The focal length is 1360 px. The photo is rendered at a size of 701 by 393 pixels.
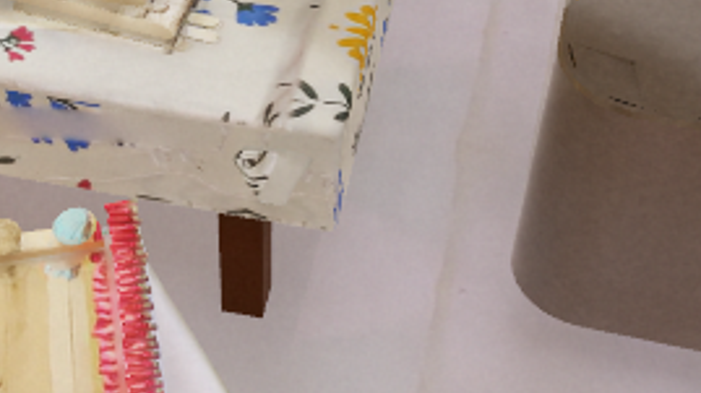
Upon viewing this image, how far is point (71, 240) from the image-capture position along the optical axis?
0.598 metres

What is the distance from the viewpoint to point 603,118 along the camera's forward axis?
2.464 ft

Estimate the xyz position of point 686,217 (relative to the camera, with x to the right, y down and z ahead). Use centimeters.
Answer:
(18.8, 1.2, 78.7)

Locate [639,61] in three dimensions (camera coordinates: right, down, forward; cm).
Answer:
(15.8, -7.4, 76.8)

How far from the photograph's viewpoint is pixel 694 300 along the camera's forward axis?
0.837 m

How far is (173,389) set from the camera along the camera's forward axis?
1.896 feet

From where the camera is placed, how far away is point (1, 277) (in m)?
0.597

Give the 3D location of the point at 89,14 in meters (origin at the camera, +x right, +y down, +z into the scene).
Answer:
(-0.158, -0.111, 0.814)

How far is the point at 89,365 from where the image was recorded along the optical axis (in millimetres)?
568

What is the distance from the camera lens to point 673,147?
75.0 centimetres

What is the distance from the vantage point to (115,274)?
0.589 m

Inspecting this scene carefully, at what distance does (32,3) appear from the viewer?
824 millimetres
